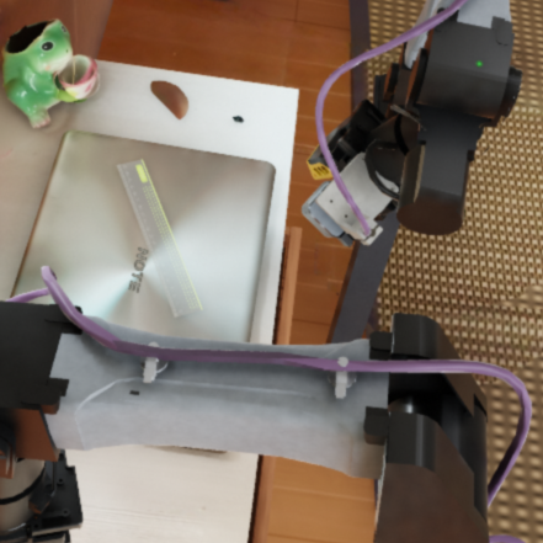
Comparing the clear ruler at [189, 302] with the spot at pixel [288, 372], the nearer to the camera is the spot at pixel [288, 372].
Looking at the green frog holder at [41, 46] and the spot at pixel [448, 228], what sits nearer the lens is the spot at pixel [448, 228].
The spot at pixel [221, 289] has a depth from the camera of 114.4 cm.
Out of the spot at pixel [381, 257] and the spot at pixel [193, 212], closest to the camera is the spot at pixel [193, 212].
As the crow flies, the green frog holder at [41, 46] to the clear ruler at [189, 302] is 34.7 cm.
From the look of it, the spot at pixel [35, 68] is 123.8 cm from the camera.
